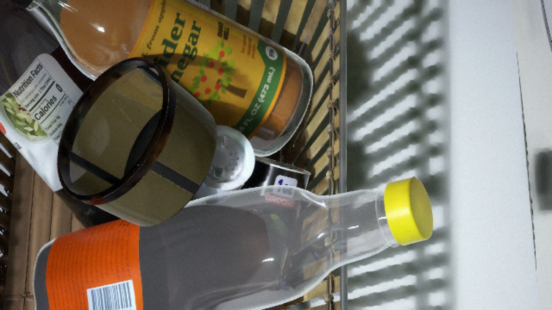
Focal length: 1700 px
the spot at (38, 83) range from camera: 100.9 cm
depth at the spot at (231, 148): 99.9 cm
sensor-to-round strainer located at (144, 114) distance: 101.9 cm
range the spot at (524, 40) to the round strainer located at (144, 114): 26.6 cm
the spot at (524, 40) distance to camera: 111.7 cm
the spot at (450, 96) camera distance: 111.4 cm
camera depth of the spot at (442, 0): 113.8 cm
